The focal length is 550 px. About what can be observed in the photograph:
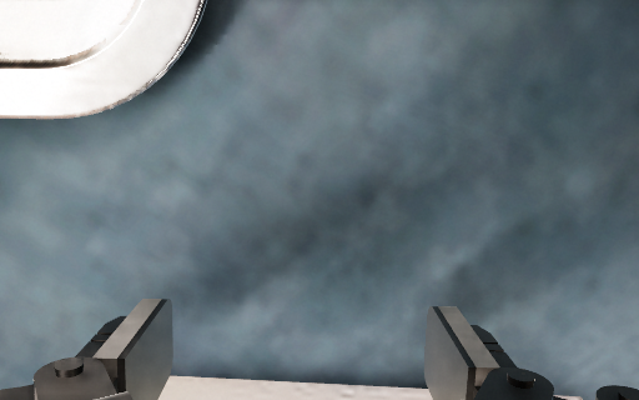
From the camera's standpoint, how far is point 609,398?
0.100 meters

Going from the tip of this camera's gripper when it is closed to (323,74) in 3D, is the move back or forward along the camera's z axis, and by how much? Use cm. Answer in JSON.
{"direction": "back", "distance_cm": 1.9}

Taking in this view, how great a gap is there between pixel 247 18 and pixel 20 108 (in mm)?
53

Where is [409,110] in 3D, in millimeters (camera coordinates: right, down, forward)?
(22, -22, 134)

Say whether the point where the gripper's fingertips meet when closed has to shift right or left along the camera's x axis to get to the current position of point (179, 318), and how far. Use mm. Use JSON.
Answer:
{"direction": "left", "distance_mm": 37}

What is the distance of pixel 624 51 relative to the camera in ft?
0.416

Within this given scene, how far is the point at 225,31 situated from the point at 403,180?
0.058 metres

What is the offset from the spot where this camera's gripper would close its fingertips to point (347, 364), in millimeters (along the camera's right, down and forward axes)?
(14, 15, 25)

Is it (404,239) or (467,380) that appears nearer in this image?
(467,380)

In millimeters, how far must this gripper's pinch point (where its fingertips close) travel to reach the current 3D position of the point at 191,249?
39

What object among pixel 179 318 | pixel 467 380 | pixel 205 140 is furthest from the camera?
pixel 179 318

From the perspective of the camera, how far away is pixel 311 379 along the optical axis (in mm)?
179

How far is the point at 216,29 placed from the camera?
12.6 centimetres

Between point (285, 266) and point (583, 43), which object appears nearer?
point (583, 43)

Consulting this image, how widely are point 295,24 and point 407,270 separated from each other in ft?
0.245

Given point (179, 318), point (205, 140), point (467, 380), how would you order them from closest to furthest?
point (467, 380) < point (205, 140) < point (179, 318)

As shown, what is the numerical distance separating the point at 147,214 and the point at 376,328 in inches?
2.96

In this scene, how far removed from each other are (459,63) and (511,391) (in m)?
0.073

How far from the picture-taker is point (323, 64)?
0.129 metres

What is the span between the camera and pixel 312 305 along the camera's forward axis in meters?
0.164

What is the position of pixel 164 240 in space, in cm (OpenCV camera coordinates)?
(-4.3, 1.1, 15.4)

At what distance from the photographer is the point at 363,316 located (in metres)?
0.166

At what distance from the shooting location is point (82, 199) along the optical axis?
5.82 inches

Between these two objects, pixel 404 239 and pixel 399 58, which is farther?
pixel 404 239

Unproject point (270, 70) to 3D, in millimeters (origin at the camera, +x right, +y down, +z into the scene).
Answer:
(-12, -31, 130)

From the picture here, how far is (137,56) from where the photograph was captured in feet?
0.372

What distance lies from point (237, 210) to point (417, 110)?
0.054 metres
